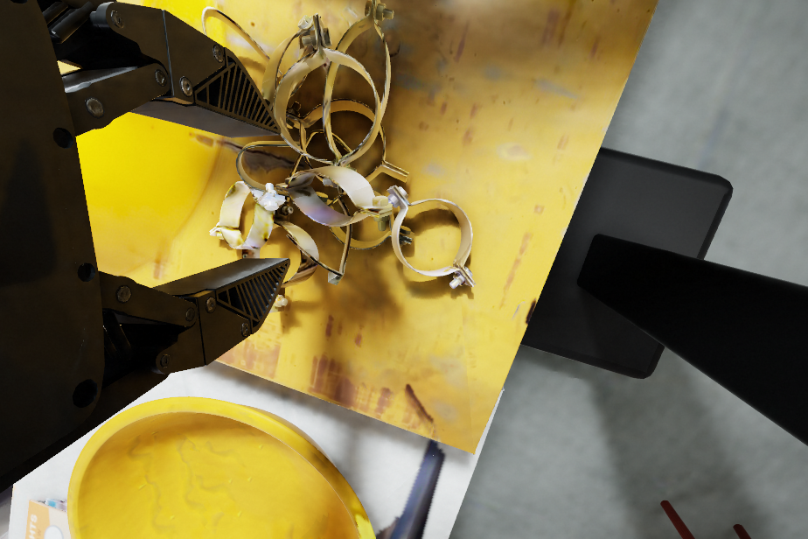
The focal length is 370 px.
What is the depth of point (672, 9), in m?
1.035
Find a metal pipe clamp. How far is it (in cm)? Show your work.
Pixel: (459, 269)
Edge pixels: (391, 240), (472, 232)
Apparent span = sqrt((472 - 391)**2 + (240 - 232)**2) = 81 px
Actual span ~ 6.5 cm
Distance from the camera = focal length * actual span / apparent span = 370 * 6.5 / 81 = 29.7 cm
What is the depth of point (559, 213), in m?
0.304
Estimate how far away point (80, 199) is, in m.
0.068
